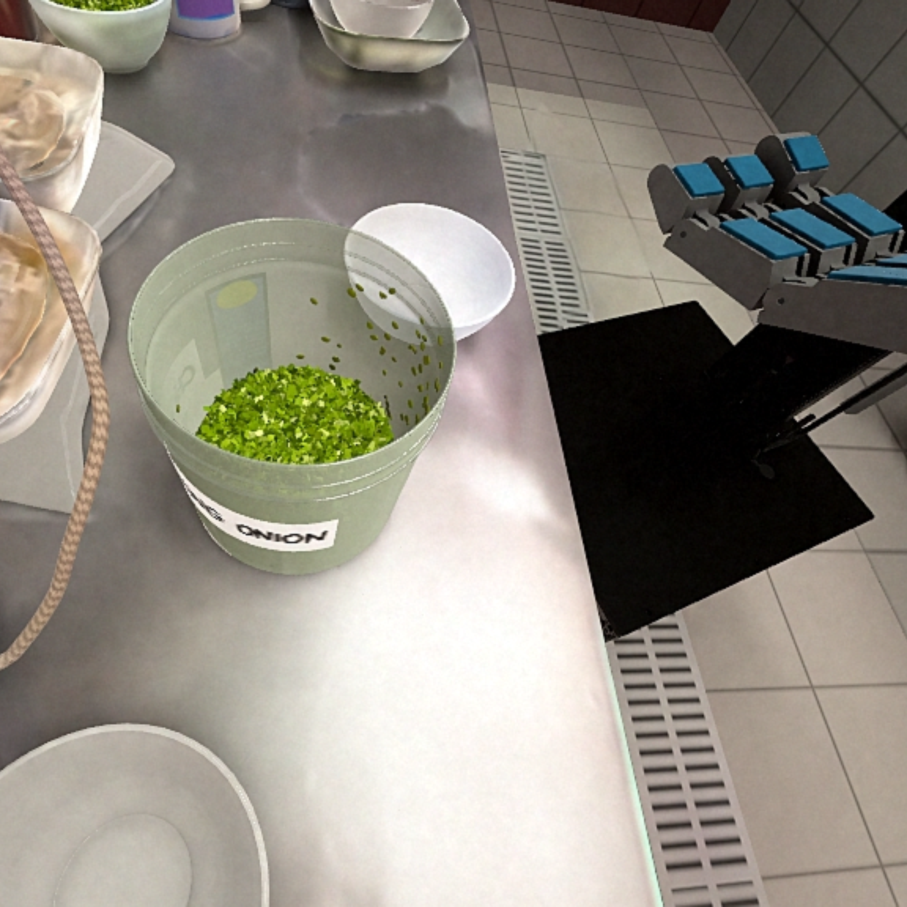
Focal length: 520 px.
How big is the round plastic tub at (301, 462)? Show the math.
True span: about 14.1 cm
Opposite edges: (222, 225), (384, 525)
Apparent span = sqrt((384 - 222)^2 + (525 - 225)^2) = 341 px
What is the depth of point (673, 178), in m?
0.252
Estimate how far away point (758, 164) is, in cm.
26.5
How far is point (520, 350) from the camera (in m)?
0.366
